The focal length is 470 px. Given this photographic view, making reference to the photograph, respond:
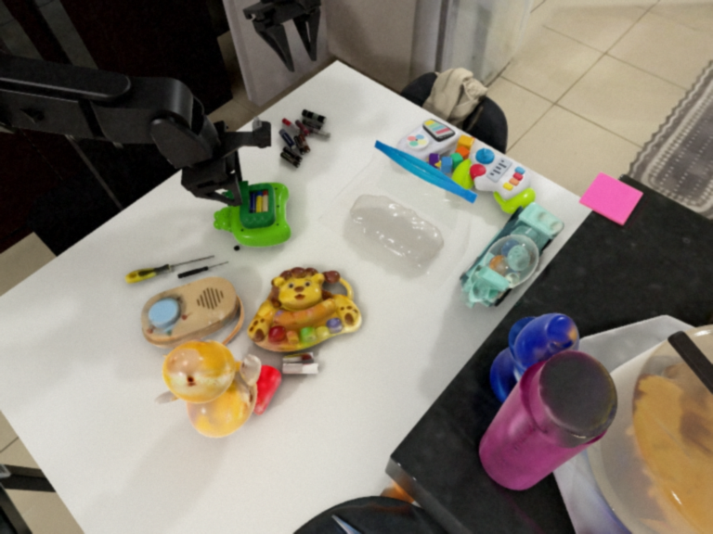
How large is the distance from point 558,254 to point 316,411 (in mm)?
401

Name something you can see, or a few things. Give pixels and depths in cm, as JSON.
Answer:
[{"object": "clear plastic bag", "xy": [433, 207], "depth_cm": 75.8}, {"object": "pink thermos bottle", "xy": [503, 454], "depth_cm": 44.9}]

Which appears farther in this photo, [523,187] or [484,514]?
[523,187]

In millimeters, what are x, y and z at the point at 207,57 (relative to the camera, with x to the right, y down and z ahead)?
(-604, -849, 1922)

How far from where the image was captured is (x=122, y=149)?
1.34 metres

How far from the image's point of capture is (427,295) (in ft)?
2.40

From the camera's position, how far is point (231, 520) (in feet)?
1.90

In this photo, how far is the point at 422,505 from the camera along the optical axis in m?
0.57

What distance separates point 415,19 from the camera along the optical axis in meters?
1.75

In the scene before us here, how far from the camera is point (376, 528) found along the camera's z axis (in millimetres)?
569

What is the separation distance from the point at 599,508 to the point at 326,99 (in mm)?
822

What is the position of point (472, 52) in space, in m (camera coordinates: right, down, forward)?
(0.451, -0.839, 1.850)

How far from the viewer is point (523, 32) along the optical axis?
216.7 centimetres

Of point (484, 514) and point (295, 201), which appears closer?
point (484, 514)

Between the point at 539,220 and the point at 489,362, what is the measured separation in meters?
0.23

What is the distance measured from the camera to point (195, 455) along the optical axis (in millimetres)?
620

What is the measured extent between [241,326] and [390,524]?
13.30 inches

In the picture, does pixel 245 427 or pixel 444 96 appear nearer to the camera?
pixel 245 427
